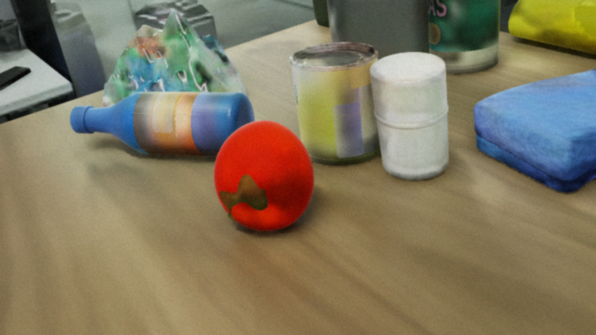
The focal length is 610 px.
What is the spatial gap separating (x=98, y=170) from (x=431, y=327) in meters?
0.225

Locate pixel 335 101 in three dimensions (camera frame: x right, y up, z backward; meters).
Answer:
(0.019, 0.033, -0.308)

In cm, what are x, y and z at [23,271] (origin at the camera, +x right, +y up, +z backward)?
(-12.6, -4.8, -28.0)

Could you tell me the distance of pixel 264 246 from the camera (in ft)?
0.894

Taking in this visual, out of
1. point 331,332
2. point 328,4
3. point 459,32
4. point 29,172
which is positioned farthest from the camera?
point 328,4

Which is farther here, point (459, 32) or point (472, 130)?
point (459, 32)

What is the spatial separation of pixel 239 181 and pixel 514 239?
11.9 centimetres

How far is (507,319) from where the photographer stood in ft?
0.708

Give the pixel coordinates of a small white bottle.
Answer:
(410, 98)

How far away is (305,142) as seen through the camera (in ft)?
1.091

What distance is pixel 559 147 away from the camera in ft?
0.894

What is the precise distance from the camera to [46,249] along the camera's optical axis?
0.294 m

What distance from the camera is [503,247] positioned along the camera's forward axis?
250 millimetres

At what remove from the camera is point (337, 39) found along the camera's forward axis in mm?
471

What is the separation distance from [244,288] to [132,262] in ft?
0.194

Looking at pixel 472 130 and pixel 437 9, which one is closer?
pixel 472 130

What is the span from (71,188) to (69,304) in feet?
0.347

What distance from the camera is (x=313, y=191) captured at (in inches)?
12.11
